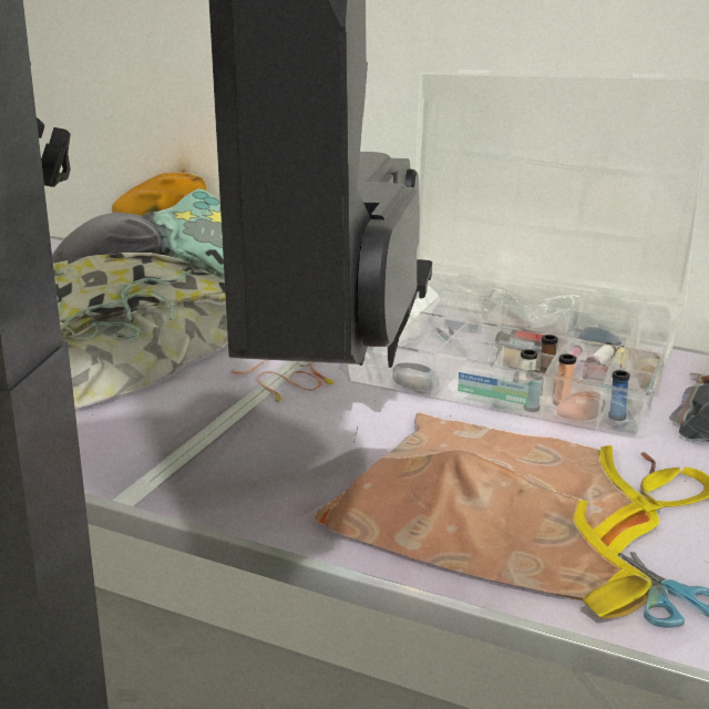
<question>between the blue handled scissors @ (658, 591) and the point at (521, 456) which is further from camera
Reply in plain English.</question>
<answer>Of the blue handled scissors @ (658, 591) and the point at (521, 456), the one farther from the camera is the point at (521, 456).</answer>
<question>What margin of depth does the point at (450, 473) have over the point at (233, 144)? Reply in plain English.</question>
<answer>With the point at (233, 144) set to zero depth, the point at (450, 473) sits at 32.6 centimetres.</answer>
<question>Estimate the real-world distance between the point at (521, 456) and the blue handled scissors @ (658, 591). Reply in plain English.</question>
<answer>The point at (521, 456) and the blue handled scissors @ (658, 591) sit about 22.6 centimetres from each other.</answer>
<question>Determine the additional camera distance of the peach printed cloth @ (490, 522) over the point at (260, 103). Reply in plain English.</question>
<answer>From the camera, the peach printed cloth @ (490, 522) is more distant than the point at (260, 103) by 31.9 centimetres.</answer>
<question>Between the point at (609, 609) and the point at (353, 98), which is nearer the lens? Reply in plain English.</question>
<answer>Of the point at (353, 98) and the point at (609, 609), nearest the camera position is the point at (353, 98).</answer>
